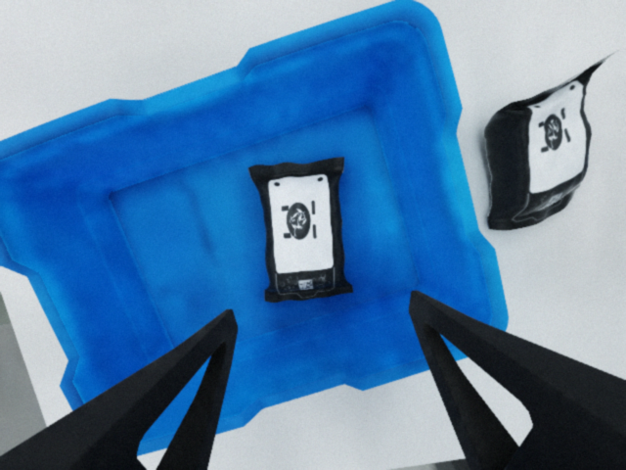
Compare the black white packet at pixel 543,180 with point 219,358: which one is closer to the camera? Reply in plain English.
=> For the black white packet at pixel 543,180 versus point 219,358, closer to the camera is point 219,358.
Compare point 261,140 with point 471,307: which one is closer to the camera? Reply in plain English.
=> For point 261,140 versus point 471,307, closer to the camera is point 471,307.
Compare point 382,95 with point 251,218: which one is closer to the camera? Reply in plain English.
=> For point 382,95 versus point 251,218, closer to the camera is point 382,95.
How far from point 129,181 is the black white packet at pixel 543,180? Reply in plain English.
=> Between the black white packet at pixel 543,180 and point 129,181, the distance is 0.367 metres.
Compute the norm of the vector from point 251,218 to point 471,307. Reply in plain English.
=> The distance of point 251,218 from point 471,307 is about 0.203 metres.
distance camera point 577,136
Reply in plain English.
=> The distance from the camera to point 577,136 comes out to 0.183 metres.
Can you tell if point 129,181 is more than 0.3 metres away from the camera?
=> no
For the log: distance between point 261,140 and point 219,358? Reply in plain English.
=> Going straight from point 261,140 to point 219,358 covers 0.183 metres.
